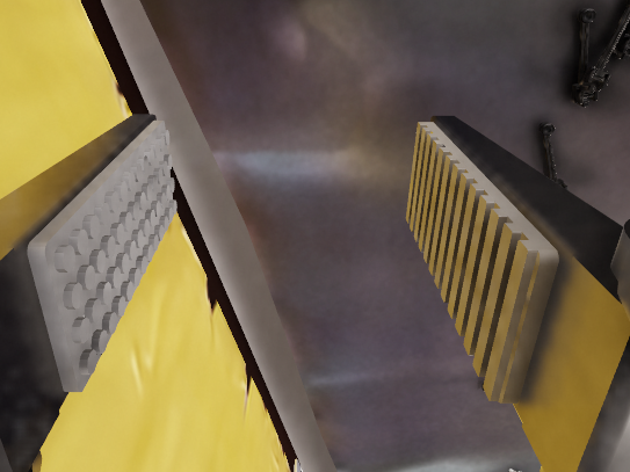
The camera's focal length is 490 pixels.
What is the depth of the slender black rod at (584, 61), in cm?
25.5
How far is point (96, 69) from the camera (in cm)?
27.1
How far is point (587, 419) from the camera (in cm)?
4.6
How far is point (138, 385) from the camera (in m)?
0.230
